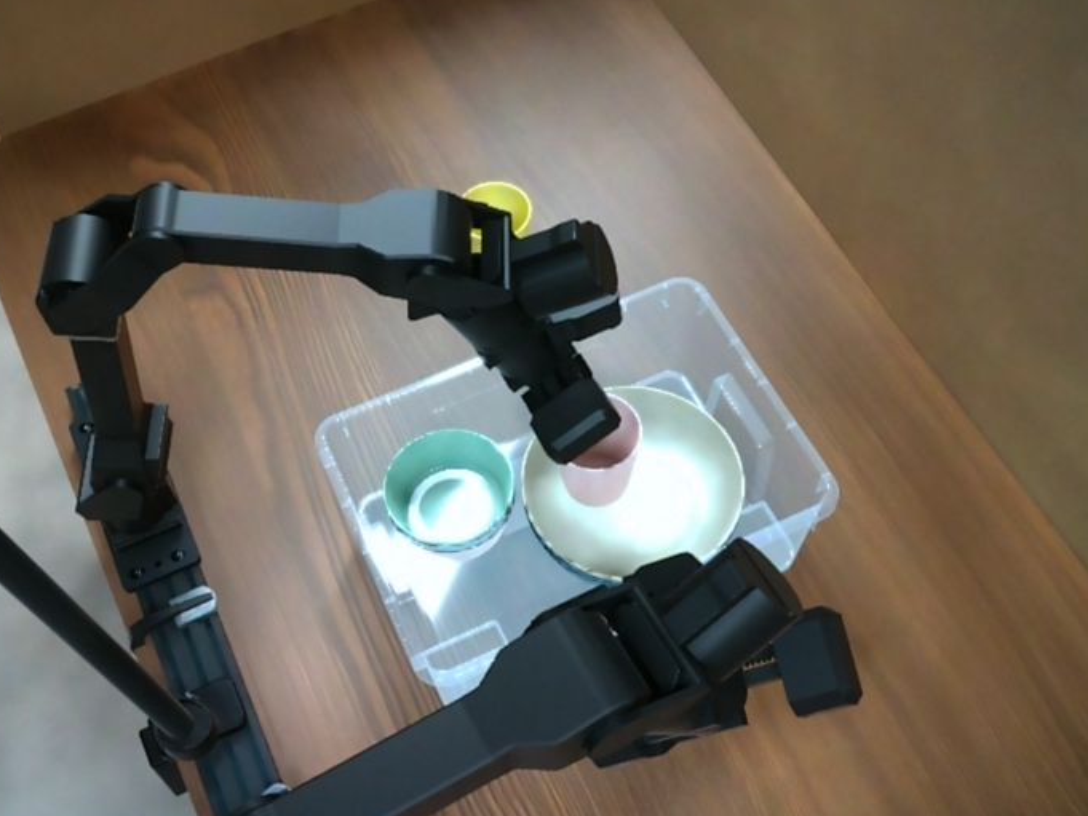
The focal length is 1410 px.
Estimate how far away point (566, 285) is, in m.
0.989
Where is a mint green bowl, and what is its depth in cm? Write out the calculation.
Position in the image: (438, 470)
Opposite edges: (383, 487), (514, 487)
Apparent span = 514 − 383 = 131 px
Real span ≈ 11.9 cm
Depth = focal length × real span ÷ apparent span = 1410 × 11.9 ÷ 131 = 128.1 cm
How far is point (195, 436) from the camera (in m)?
1.406
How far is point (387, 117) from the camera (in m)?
1.631
